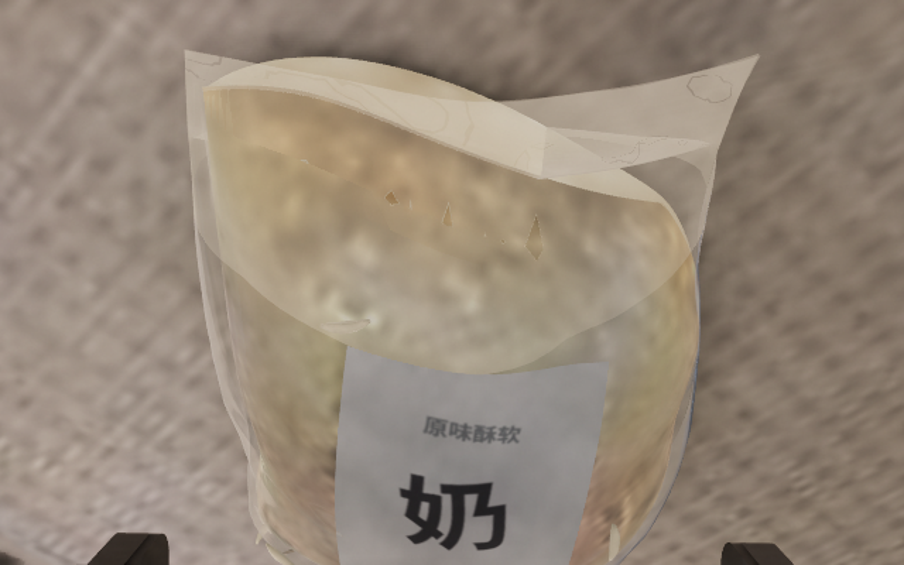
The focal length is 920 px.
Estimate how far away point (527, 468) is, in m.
0.157
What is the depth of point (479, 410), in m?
0.148
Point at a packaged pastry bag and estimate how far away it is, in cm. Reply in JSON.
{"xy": [396, 246], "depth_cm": 14.1}
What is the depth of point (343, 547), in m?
0.178
